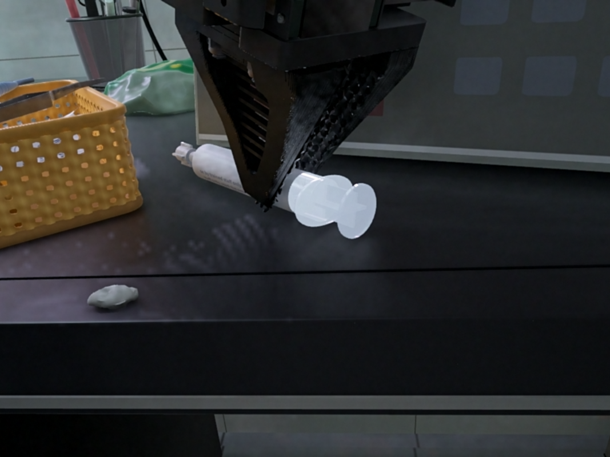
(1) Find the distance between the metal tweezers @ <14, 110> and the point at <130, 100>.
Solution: 22.4 centimetres
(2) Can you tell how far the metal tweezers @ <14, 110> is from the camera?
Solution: 20.7 centimetres
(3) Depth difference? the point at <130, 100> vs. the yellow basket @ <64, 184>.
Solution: 21.2 centimetres
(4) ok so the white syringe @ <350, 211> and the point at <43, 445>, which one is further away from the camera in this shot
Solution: the point at <43, 445>
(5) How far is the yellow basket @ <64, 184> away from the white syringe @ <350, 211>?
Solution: 12.4 centimetres
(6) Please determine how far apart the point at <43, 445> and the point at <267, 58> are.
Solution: 43.2 centimetres
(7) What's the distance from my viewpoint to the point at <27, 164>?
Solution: 19.7 centimetres
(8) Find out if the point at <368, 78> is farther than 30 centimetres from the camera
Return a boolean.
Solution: false
